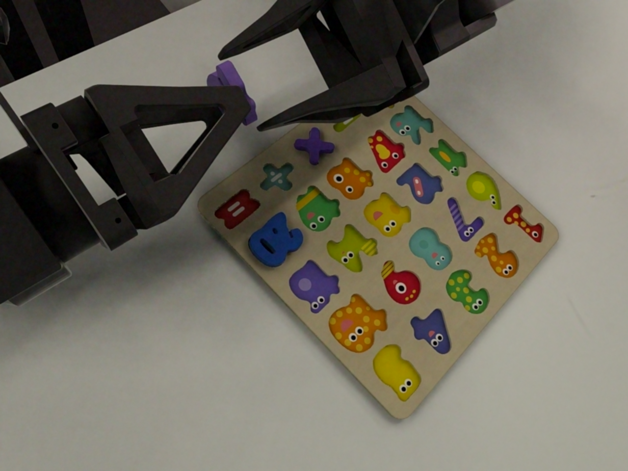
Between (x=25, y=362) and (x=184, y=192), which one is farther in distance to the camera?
(x=25, y=362)

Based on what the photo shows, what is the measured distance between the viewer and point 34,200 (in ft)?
0.728

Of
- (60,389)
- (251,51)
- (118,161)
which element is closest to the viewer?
(118,161)

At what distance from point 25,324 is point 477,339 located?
0.334m

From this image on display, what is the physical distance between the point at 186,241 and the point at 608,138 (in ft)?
1.381

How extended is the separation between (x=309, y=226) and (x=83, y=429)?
0.700 ft

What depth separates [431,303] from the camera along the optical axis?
0.400m

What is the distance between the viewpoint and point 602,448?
390 millimetres

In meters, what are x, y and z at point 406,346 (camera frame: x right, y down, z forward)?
(0.070, 0.085, 0.384)

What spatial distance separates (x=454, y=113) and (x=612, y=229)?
0.180 m

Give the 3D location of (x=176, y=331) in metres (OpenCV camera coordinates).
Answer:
(-0.099, 0.069, 0.363)

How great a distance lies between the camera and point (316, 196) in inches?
16.45

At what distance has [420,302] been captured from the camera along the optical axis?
0.399 metres

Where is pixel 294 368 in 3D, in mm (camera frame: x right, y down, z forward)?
(-15, 97, 369)

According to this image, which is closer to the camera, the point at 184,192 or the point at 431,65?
the point at 184,192

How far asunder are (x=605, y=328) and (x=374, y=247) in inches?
8.24

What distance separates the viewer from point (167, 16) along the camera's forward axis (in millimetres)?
458

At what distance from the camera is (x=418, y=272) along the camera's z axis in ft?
1.338

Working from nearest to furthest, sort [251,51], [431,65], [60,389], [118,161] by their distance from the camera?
[118,161] → [60,389] → [251,51] → [431,65]

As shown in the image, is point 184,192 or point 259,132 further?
point 259,132

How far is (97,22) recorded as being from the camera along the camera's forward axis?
1.105 m

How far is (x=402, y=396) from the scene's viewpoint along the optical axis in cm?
37.3

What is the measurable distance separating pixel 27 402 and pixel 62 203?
0.177m
